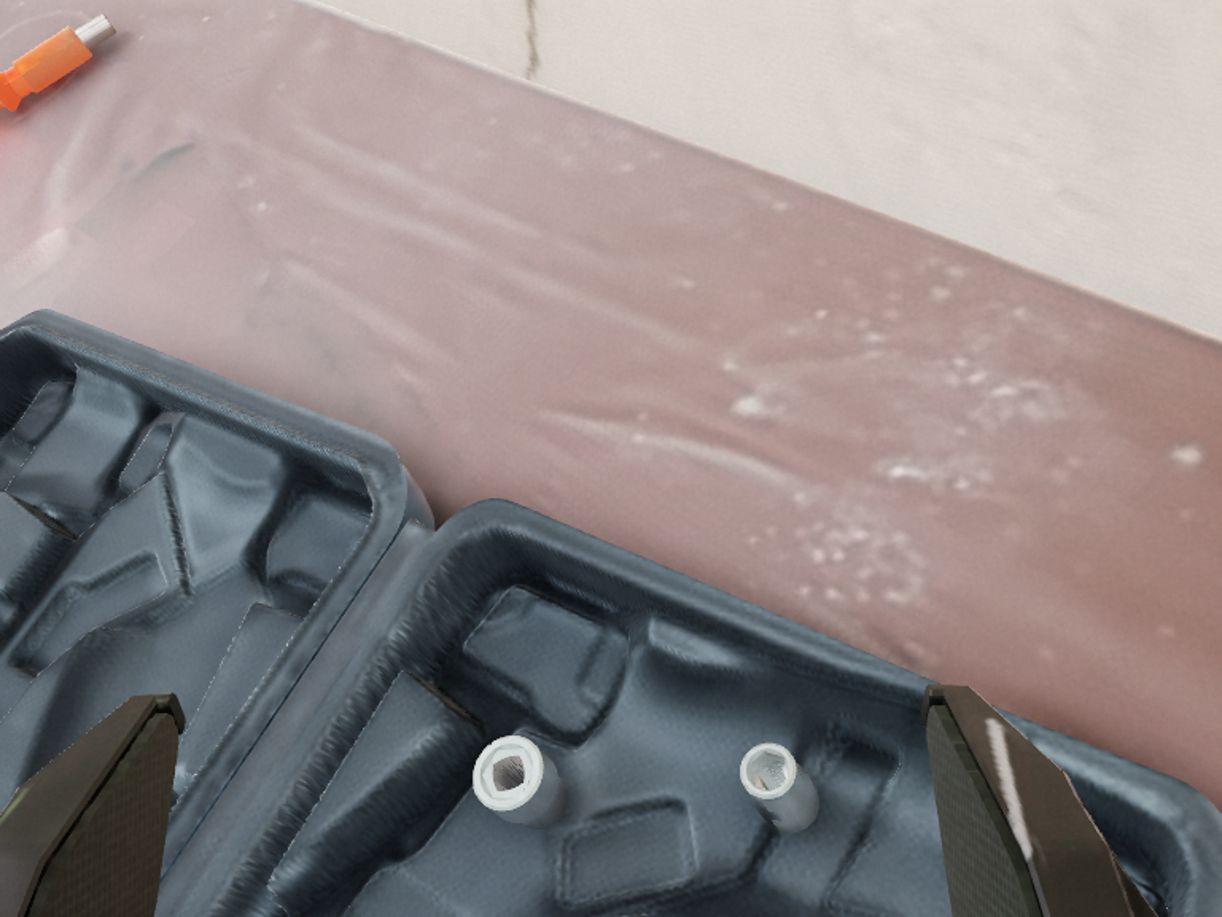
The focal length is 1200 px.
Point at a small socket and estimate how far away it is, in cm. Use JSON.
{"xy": [786, 796], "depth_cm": 23.4}
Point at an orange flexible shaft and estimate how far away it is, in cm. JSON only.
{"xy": [73, 45], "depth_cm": 51.0}
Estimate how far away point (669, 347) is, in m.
0.34
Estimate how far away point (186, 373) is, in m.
0.35
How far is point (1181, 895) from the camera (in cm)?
21.2
